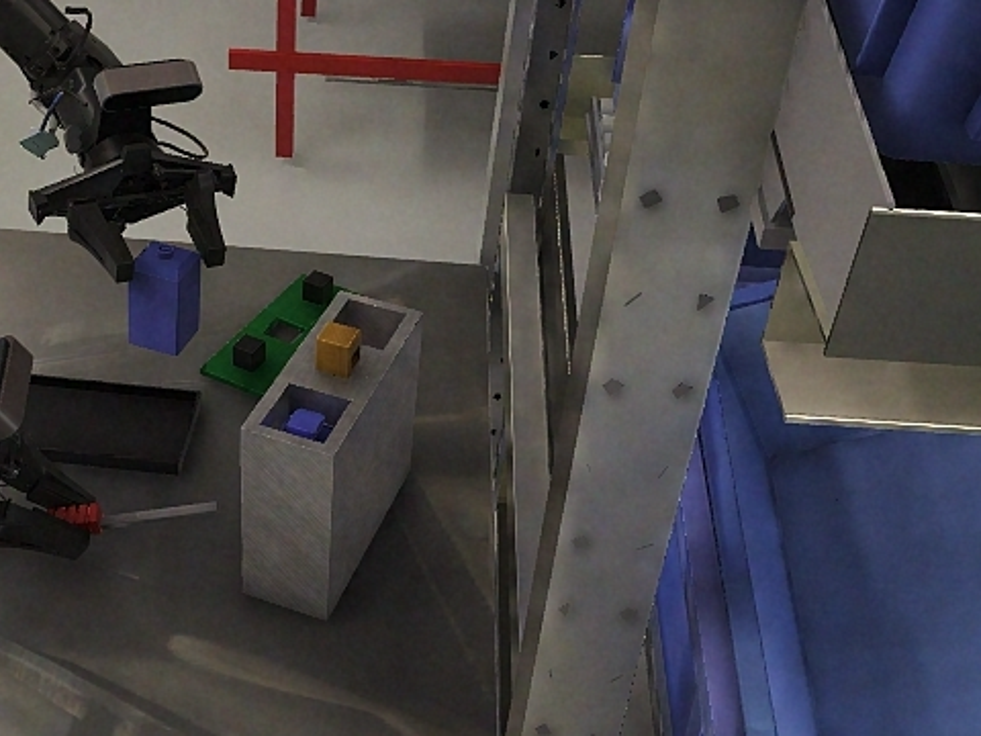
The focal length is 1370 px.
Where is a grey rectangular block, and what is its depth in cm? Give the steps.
Location: (358, 356)
Edge pixels: (274, 602), (374, 300)
Size in the image = √((374 − 274)² + (602 − 300)²) = 318 px
Physical size ≈ 22.9 cm
Distance = focal length × physical size ÷ size in the image = 1370 × 22.9 ÷ 318 = 98.7 cm
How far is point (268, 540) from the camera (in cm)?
93.8
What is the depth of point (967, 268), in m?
0.44
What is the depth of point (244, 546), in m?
0.95
